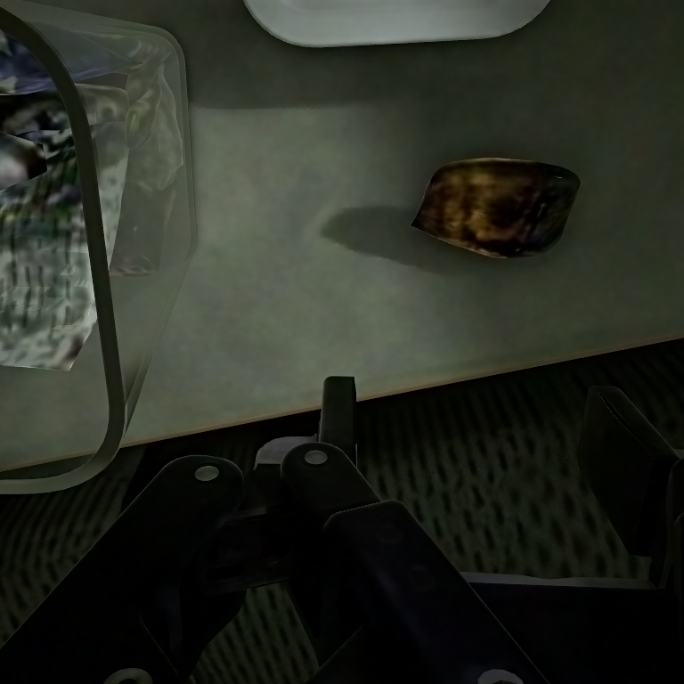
Judging by eye, the clear storage bin at (55, 437) is 0.175 metres from the camera.
Judging by eye, point (186, 586) is 0.118 metres from the camera.
Judging by eye, the dark brown snack packet at (529, 201) is 0.242 metres from the camera.
Judging by eye, point (663, 351) is 0.441 metres from the camera.
Judging by eye, point (321, 364) is 0.312 metres from the camera.
Judging by eye, point (316, 422) is 0.468 metres from the camera.
Relative to the camera, point (117, 659) sits at a depth of 0.078 metres.
